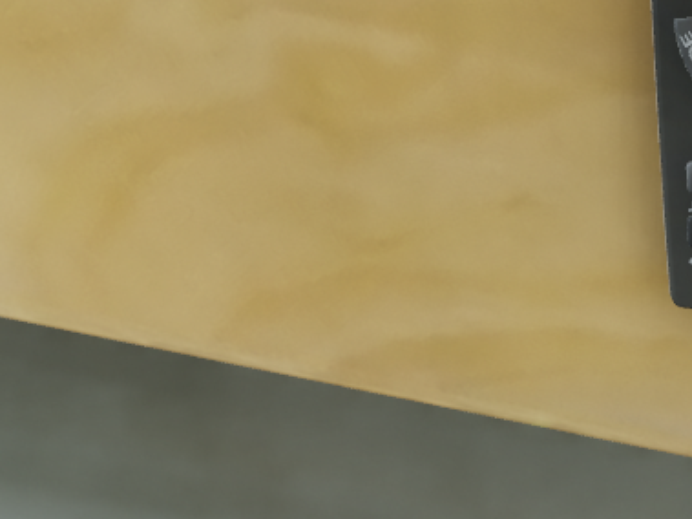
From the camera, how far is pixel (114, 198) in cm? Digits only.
35.3
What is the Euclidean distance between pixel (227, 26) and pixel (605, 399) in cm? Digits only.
9.8
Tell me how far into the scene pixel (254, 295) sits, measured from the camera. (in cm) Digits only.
35.4
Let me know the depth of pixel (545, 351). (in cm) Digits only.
35.0
